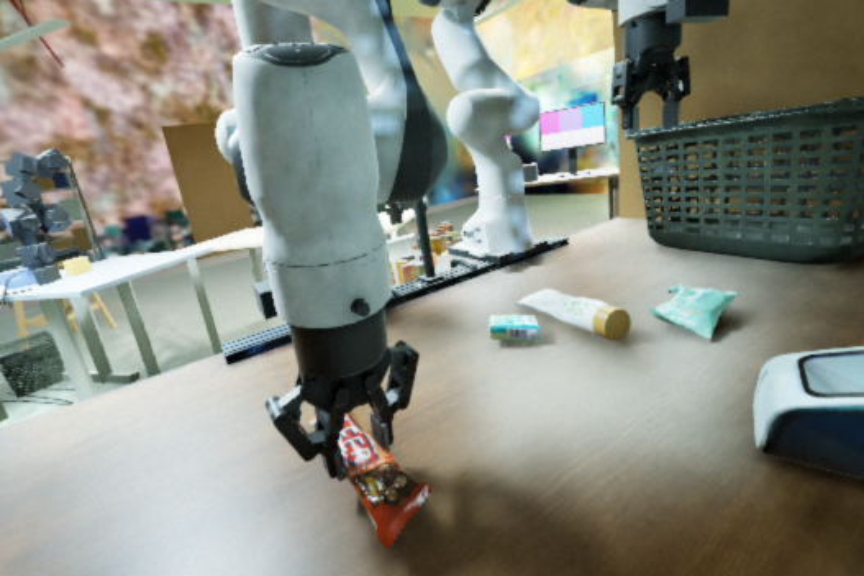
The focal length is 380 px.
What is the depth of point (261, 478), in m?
0.394
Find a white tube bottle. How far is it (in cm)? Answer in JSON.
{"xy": [613, 317], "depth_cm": 53.5}
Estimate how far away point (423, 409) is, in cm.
46.3
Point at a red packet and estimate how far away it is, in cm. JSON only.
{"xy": [387, 506], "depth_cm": 29.1}
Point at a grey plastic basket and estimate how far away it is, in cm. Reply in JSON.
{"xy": [741, 230], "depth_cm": 75.4}
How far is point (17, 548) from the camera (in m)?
0.355
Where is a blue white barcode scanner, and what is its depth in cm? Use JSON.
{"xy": [832, 425], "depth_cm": 29.2}
